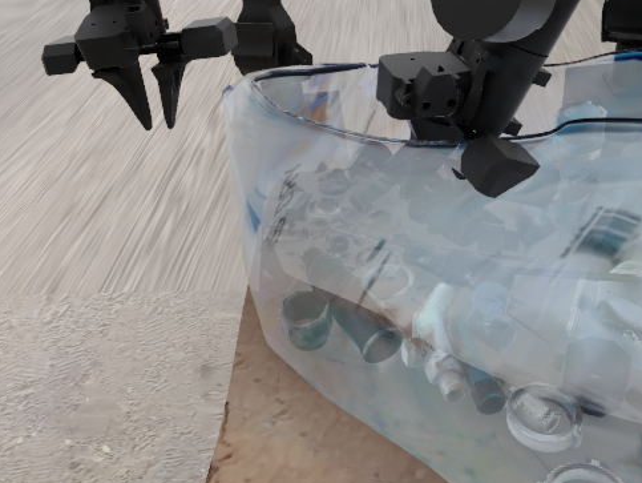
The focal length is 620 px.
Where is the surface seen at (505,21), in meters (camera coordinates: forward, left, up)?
(0.359, -0.105, 0.125)

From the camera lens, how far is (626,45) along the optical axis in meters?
0.771

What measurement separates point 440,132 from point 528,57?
10.9 cm

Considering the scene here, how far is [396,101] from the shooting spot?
17.36 inches

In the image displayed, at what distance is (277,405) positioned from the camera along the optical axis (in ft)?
1.678

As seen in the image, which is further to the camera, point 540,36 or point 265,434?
point 265,434

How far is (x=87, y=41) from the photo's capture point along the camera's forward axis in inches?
20.66

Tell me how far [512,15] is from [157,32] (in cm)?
32.2

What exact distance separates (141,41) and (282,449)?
359 mm

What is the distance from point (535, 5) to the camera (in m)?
0.371

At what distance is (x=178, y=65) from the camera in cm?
58.6

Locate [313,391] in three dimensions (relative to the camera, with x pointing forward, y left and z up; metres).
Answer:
(0.517, 0.007, -0.124)

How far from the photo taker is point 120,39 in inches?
20.60

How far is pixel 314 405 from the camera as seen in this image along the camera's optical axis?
50.6cm

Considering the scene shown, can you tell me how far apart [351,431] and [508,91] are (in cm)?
27.9

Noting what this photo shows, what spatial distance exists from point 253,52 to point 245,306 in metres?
0.353

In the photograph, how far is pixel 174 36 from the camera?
0.594 meters

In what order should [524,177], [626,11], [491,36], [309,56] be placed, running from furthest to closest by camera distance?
[309,56] > [626,11] > [524,177] > [491,36]

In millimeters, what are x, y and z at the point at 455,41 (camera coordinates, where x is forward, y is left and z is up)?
(468, -100, 149)

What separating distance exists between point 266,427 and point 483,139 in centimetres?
27.5

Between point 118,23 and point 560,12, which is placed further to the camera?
point 118,23

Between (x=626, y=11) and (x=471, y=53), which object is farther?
(x=626, y=11)

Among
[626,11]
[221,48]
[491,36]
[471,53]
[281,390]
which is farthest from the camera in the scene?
[626,11]
